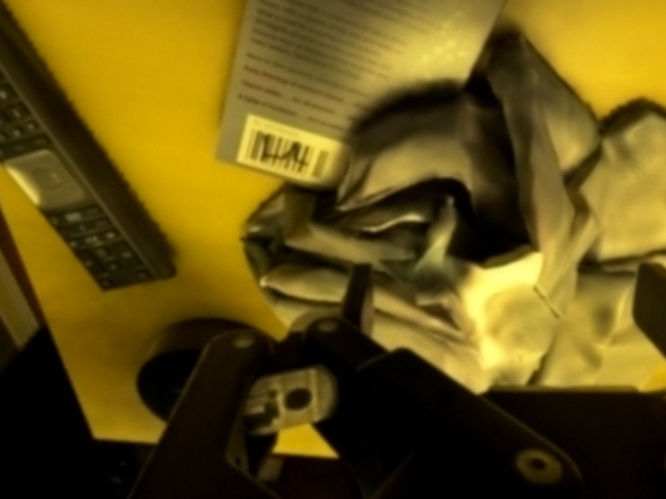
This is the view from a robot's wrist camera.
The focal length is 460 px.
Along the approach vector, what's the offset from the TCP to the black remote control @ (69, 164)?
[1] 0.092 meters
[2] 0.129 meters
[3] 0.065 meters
[1]
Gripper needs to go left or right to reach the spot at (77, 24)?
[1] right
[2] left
[2]
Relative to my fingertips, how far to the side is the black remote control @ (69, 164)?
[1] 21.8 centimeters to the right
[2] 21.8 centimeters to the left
[2]
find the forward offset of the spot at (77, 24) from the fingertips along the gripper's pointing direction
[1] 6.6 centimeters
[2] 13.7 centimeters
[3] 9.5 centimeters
[3]
